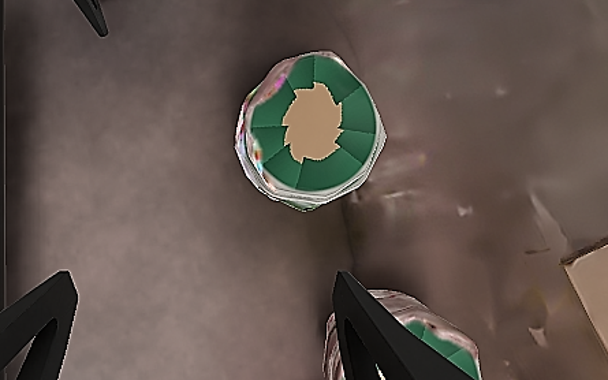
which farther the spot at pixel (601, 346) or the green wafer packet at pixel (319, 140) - the spot at pixel (601, 346)
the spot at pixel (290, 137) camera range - 23.5 cm
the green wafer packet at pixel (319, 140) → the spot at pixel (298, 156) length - 1.6 cm
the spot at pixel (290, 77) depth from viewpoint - 23.6 cm
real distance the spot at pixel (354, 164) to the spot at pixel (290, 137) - 4.3 cm
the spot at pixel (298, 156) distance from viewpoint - 23.4 cm
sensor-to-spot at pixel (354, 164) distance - 23.5 cm
